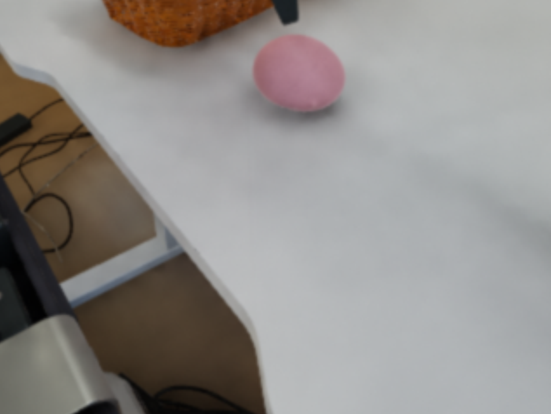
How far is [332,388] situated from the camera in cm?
28.1

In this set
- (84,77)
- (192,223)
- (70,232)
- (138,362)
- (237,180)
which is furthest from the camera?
(70,232)

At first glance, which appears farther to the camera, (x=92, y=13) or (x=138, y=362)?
(x=138, y=362)

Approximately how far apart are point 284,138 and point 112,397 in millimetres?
224

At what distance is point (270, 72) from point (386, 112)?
0.096 metres

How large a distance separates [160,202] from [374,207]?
0.134 metres

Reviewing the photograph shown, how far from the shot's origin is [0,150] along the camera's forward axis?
148.7 centimetres

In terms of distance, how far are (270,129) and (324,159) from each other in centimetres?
4.8

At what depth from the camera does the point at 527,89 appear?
0.465 metres

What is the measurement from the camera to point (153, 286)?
121.0 centimetres

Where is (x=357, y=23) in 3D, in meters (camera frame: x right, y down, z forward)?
(0.072, -0.177, 0.536)

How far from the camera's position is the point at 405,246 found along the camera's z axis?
346 mm

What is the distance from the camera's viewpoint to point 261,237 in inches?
13.43

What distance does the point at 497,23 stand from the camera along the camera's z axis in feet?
1.767

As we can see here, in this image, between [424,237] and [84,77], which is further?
[84,77]

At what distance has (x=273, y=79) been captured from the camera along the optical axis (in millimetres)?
398

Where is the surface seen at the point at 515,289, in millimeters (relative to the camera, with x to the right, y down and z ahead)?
(116, 40, 332)
